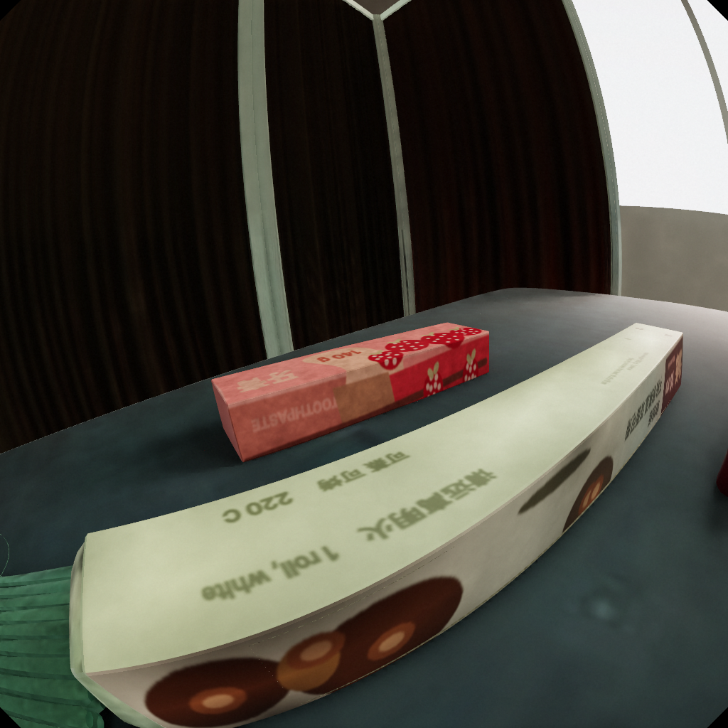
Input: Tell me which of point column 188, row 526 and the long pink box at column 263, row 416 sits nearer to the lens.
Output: Point column 188, row 526
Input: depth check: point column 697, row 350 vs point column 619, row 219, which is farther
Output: Point column 619, row 219
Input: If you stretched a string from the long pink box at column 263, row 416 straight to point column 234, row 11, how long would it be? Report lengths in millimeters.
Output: 895 mm
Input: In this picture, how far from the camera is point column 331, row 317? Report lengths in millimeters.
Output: 829 mm
